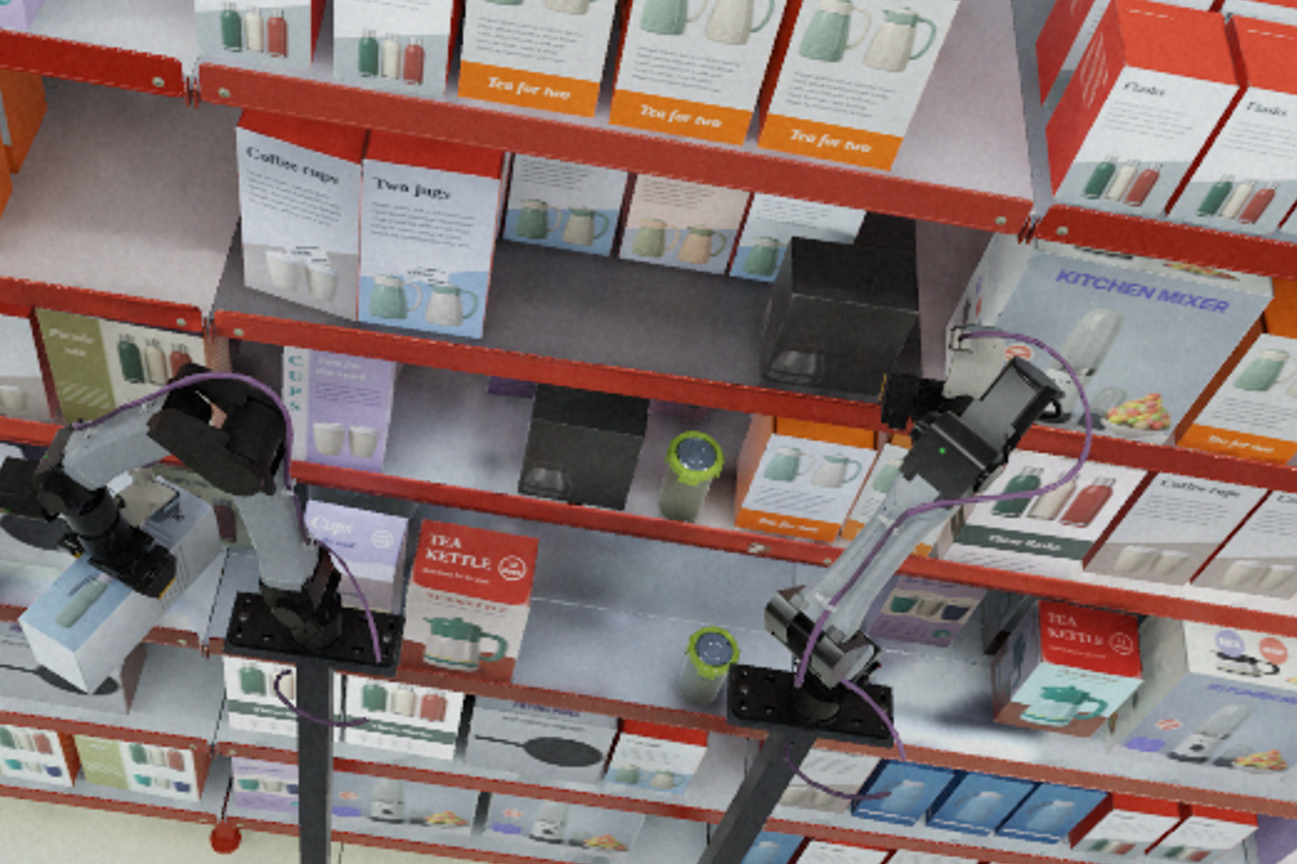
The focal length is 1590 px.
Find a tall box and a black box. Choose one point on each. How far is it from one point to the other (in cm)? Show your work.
Tall box: pixel (322, 255), depth ≈ 177.8 cm
Black box: pixel (812, 342), depth ≈ 182.5 cm
Gap across the image ≈ 56.4 cm
Depth gap = 182.5 - 177.8 = 4.7 cm
Straight-line distance = √(gap across the image² + depth gap²) = √(56.4² + 4.7²) = 56.6 cm
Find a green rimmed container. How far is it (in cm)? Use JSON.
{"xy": [695, 474], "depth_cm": 202.4}
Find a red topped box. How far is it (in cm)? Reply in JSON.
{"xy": [1061, 688], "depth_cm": 229.0}
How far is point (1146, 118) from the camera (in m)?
1.52
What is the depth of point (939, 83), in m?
1.70
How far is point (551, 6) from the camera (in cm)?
148.1
